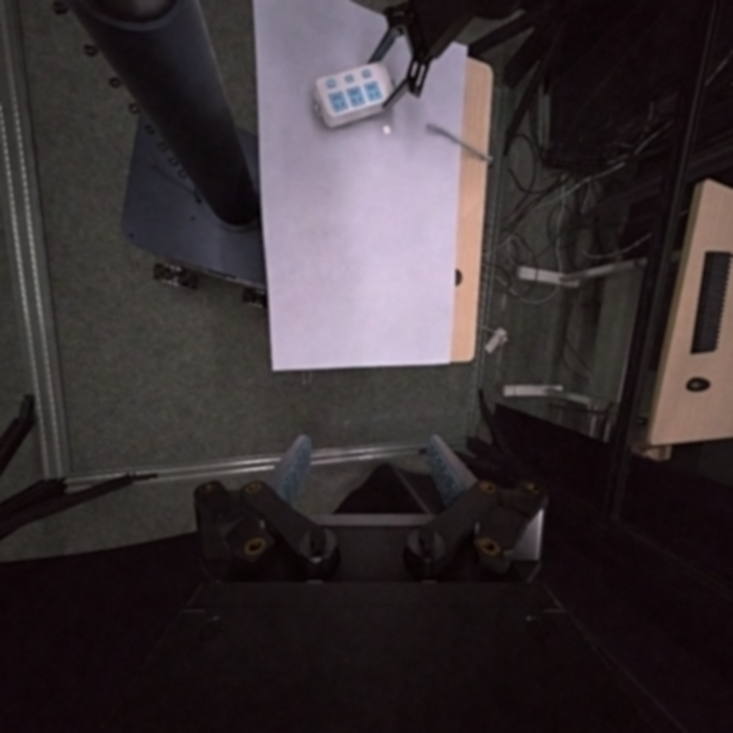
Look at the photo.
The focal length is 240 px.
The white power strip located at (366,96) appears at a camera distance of fifty-one centimetres.
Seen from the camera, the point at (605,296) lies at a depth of one hundred thirty-five centimetres.
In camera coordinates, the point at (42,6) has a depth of eighty-three centimetres.
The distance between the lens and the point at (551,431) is one hundred twenty-three centimetres.
